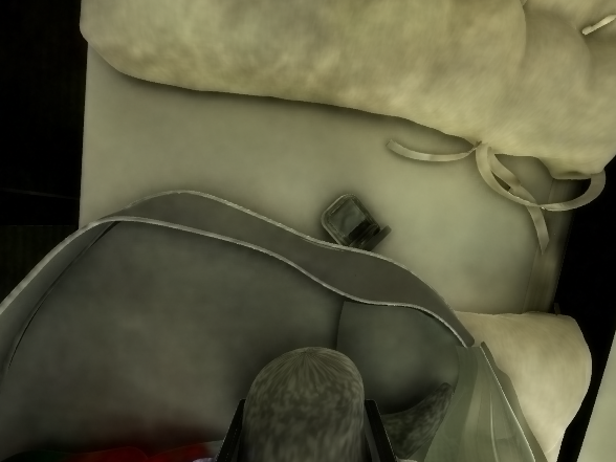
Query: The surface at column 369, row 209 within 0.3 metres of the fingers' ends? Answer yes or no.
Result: Yes.
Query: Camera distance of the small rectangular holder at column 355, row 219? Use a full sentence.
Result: Measured from the camera, the small rectangular holder is 0.189 metres away.
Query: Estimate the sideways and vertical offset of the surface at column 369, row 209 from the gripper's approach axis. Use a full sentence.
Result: In the gripper frame, pointing the fingers straight at the surface at column 369, row 209 calls for a shift of 0.062 metres to the right and 0.117 metres up.
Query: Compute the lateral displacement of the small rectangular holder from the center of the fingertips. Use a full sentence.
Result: Relative to the jaws, the side-to-side position of the small rectangular holder is 0.044 metres to the right.
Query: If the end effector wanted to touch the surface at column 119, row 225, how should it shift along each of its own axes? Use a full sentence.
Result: In the tool frame, the surface at column 119, row 225 is offset from the fingertips by 0.129 metres to the left, 0.100 metres up and 0.039 metres forward.
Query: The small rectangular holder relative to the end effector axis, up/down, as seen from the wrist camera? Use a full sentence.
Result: The vertical component of the small rectangular holder's offset from the gripper axis, in the wrist image, is 0.106 metres up.
